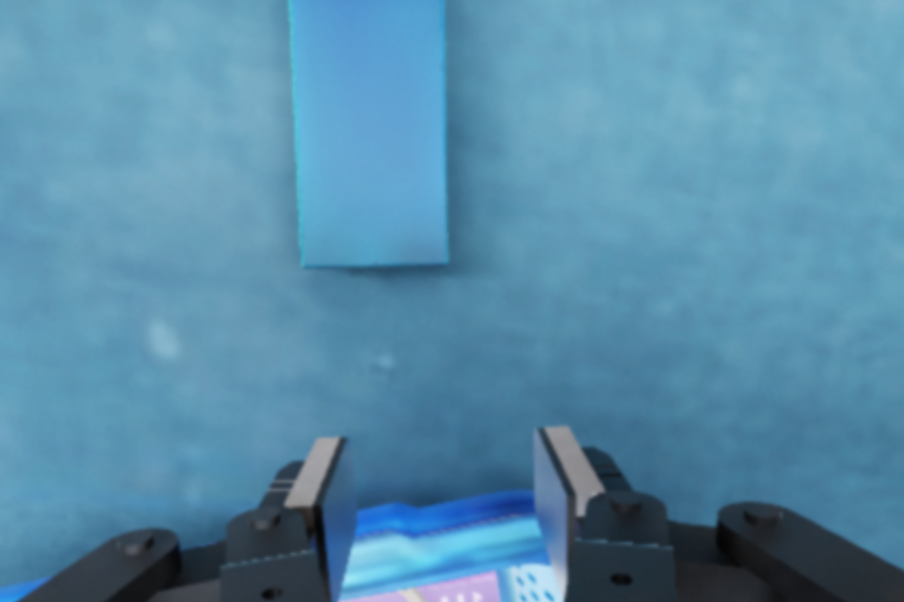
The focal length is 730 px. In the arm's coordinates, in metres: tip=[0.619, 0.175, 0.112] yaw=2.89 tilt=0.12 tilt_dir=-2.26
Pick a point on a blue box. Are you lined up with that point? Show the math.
Blue box: at (387, 146)
Where the gripper would land: (422, 372)
Offset right in the image ≈ -0.009 m
Offset up in the image ≈ 0.087 m
Image right, in the arm's axes = (cos(yaw), sin(yaw)) = (cos(2.89), sin(2.89)) = (-0.969, 0.249)
Image up, in the arm's axes = (-sin(yaw), cos(yaw)) = (-0.249, -0.969)
Move = offset right × image right + offset up × image up = -0.009 × (-0.969, 0.249) + 0.087 × (-0.249, -0.969) = (-0.013, -0.087) m
Target = tip + move = (0.619, 0.175) + (-0.013, -0.087) = (0.606, 0.088) m
Length of the move = √((-0.013)² + (-0.087)²) = 0.088 m
Lined up (within 0.02 m)? 0.088 ≥ 0.02, so no
